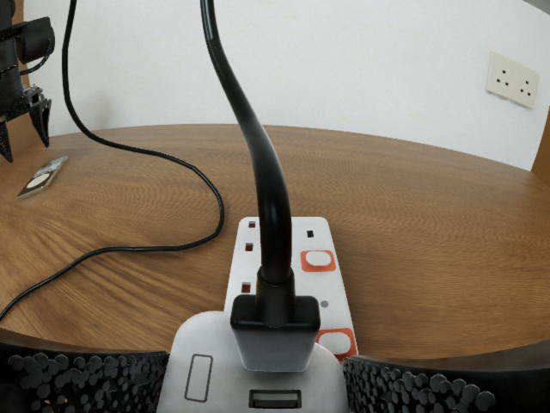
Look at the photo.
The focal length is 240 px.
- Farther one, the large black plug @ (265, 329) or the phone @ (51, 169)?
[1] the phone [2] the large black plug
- 1
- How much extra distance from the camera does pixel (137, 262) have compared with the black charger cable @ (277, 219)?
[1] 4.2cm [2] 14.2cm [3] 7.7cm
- 2
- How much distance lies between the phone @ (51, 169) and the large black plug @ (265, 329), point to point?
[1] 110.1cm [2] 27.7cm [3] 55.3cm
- 3
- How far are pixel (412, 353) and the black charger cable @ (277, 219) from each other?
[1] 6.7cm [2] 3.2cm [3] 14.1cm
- 3
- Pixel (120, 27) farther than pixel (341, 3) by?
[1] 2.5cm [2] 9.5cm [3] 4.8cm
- 2
